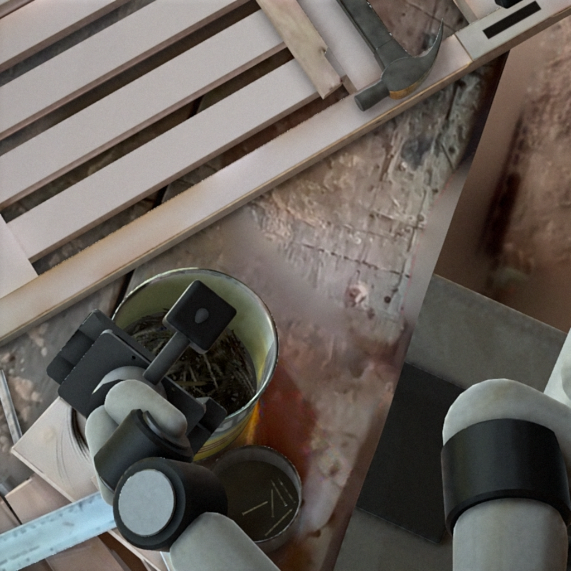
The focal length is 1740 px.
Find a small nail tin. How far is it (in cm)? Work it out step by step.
Pixel: (254, 464)
Opposite edges: (222, 454), (296, 525)
Span in the image = sqrt((296 - 222)^2 + (525 - 454)^2) = 103 px
Real span: about 10.2 cm
Distance from the camera = focal length * real span / span in the image = 1740 * 10.2 / 103 = 172.3 cm
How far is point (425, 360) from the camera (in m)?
2.268
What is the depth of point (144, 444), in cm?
123.4
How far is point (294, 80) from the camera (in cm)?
183.1
